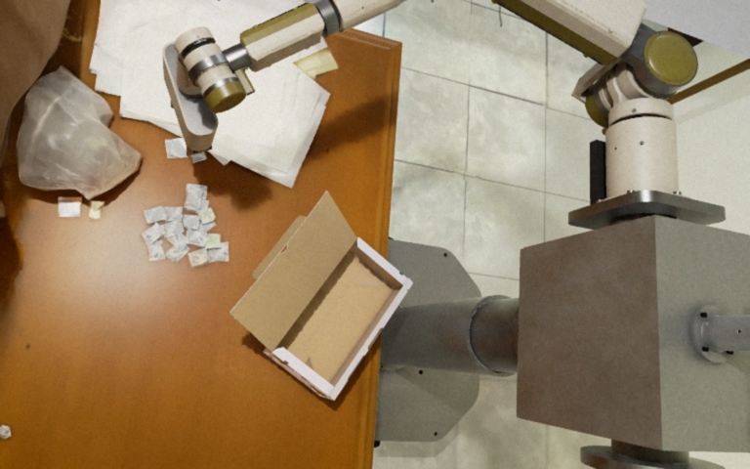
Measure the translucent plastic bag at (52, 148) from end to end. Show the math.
True size ≈ 20.1 cm
Opposite edges: (18, 172), (111, 109)
Size in pixels = √((111 − 18)² + (172 − 109)²) = 112 px
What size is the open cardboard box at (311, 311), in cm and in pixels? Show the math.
True size ≈ 28.4 cm
Opposite edges: (274, 361), (365, 242)
Size in pixels = √((365 − 274)² + (361 − 242)²) = 150 px
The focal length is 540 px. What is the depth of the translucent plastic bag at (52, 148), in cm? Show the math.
Distance = focal length × true size ÷ size in pixels = 540 × 20.1 ÷ 112 = 96.9 cm
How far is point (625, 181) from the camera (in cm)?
74.7
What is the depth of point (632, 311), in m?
0.657
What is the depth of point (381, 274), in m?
1.165
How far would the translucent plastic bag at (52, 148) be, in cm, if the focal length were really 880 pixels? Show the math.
Distance = focal length × true size ÷ size in pixels = 880 × 20.1 ÷ 112 = 157.9 cm
